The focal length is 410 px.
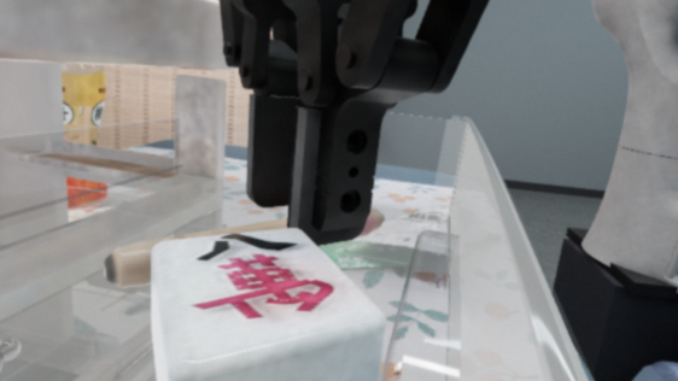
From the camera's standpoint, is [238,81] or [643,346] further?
[238,81]

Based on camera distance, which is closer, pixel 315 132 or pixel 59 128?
pixel 315 132

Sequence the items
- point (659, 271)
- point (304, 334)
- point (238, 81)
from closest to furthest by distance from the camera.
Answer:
point (304, 334) → point (659, 271) → point (238, 81)

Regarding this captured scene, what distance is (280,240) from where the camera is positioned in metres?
0.10

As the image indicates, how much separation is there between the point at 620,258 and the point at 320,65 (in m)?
0.51

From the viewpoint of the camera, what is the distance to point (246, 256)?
87 millimetres

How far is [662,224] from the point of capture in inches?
16.80

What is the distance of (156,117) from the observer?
105.2 cm

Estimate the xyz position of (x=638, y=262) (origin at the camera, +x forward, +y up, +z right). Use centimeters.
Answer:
(44.5, -8.3, 34.4)

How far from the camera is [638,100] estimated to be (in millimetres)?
443

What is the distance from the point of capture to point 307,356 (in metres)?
0.06

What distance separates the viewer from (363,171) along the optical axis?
0.355 ft

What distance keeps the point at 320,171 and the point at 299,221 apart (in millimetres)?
15

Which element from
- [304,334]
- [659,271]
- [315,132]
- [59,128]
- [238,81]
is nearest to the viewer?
[304,334]

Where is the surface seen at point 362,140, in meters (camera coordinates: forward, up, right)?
(0.107, 0.013, 0.006)

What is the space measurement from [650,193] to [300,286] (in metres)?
0.51

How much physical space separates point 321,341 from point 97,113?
21.69 inches

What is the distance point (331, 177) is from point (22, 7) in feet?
0.27

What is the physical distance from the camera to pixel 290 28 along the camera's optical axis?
154 millimetres

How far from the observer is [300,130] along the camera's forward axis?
10.6 centimetres

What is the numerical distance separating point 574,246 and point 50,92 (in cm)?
58.7

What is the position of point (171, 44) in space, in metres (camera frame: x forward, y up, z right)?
(0.155, 0.054, -0.061)

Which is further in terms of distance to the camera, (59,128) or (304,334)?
(59,128)
